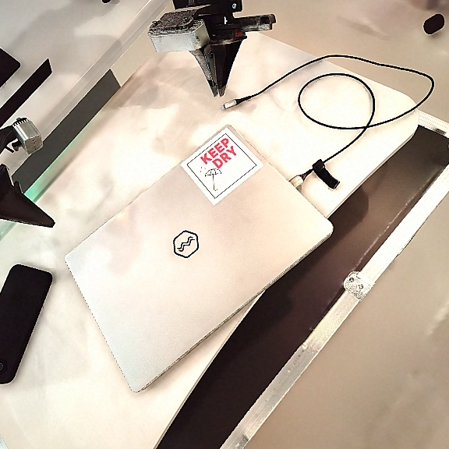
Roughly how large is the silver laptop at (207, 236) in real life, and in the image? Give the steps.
Physical size ≈ 32.1 cm
Opposite edges: (99, 327), (282, 175)
Size in pixels = √((282 − 99)² + (327 − 175)²) = 238 px
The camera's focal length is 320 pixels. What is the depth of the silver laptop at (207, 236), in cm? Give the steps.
Depth = focal length × physical size ÷ size in pixels = 320 × 32.1 ÷ 238 = 43.2 cm
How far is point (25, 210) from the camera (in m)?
0.379
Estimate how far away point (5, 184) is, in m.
0.367
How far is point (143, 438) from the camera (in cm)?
38.9
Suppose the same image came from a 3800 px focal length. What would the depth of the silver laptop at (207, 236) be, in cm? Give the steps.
Depth = focal length × physical size ÷ size in pixels = 3800 × 32.1 ÷ 238 = 512.5 cm
